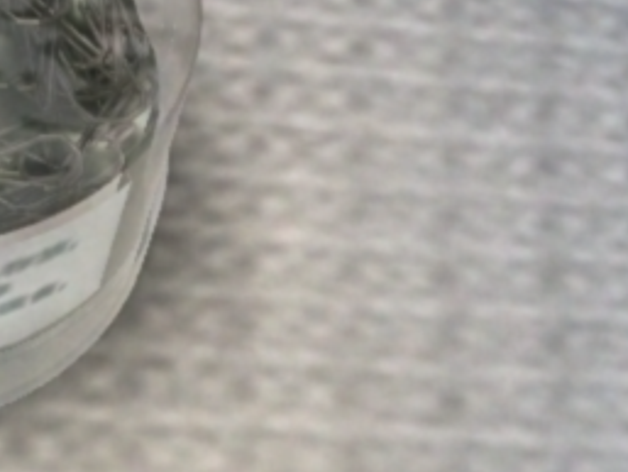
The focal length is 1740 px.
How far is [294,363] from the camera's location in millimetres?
187

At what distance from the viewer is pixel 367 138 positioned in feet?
0.679

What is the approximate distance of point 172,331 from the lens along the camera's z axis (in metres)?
0.185

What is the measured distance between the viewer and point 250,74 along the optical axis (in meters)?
0.208

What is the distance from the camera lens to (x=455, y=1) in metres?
0.222

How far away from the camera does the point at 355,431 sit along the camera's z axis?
0.184 m

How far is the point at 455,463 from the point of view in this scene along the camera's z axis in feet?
0.608

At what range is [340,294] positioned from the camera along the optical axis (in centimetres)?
19.4
